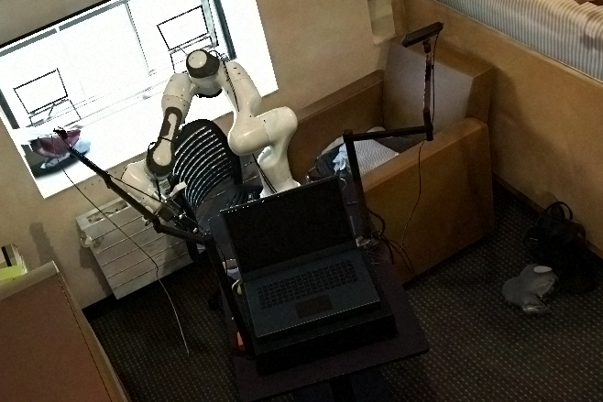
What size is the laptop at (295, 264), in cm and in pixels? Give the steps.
Actual size: about 44.6 cm
Opposite edges: (274, 194), (315, 325)
Size in the image = sqrt((315 - 274)^2 + (325 - 194)^2) = 137 px
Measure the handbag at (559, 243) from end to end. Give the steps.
Actual size: about 38.8 cm
Opposite edges: (538, 215), (593, 290)
Size in the image = sqrt((593 - 538)^2 + (290 - 215)^2) = 93 px
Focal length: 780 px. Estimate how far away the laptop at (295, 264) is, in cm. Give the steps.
Depth = focal length * actual size / size in the image = 780 * 44.6 / 137 = 253.9 cm
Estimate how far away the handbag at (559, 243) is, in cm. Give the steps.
Depth = focal length * actual size / size in the image = 780 * 38.8 / 93 = 325.4 cm
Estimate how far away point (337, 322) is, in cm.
239.3
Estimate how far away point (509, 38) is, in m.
3.012
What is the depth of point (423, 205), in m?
3.276
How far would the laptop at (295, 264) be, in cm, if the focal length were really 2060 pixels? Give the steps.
Depth = focal length * actual size / size in the image = 2060 * 44.6 / 137 = 670.6 cm
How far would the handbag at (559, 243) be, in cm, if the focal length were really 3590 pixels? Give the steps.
Depth = focal length * actual size / size in the image = 3590 * 38.8 / 93 = 1497.8 cm
